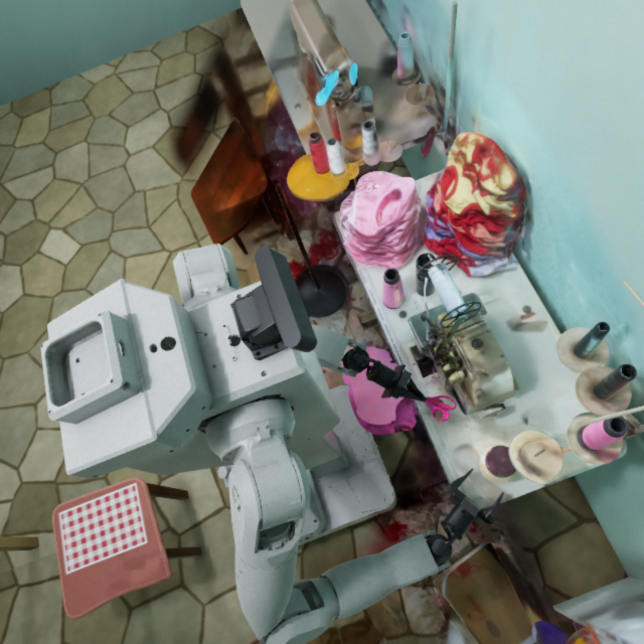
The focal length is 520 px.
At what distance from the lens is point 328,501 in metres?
1.94

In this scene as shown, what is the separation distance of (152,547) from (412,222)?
1.38 metres

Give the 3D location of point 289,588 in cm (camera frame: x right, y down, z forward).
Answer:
(-6.1, 49.5, 96.4)

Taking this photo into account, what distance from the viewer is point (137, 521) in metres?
1.81

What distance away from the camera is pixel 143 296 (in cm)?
81.8

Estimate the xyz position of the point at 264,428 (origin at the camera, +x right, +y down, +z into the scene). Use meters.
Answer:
(-0.095, 0.174, 0.848)

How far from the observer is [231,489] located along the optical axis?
0.87 m

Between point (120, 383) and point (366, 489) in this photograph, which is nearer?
point (120, 383)

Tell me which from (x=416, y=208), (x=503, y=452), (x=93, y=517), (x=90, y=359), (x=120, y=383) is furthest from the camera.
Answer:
(x=93, y=517)

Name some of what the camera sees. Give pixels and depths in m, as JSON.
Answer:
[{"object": "pink handled scissors", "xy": [433, 404], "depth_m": 1.472}, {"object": "stool", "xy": [100, 566], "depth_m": 1.771}, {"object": "beige thread holder", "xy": [537, 465], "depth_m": 1.276}, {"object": "white thread cone", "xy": [368, 148], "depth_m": 1.660}]

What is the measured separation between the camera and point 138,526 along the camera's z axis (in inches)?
70.83

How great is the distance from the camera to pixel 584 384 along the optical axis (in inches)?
50.27

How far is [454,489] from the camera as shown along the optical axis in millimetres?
1341

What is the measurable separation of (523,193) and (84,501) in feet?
5.89

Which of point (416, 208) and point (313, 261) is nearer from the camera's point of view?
point (416, 208)

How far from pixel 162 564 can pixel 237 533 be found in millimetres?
1043

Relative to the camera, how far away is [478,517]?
130.4 centimetres

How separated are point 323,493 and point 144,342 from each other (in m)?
1.35
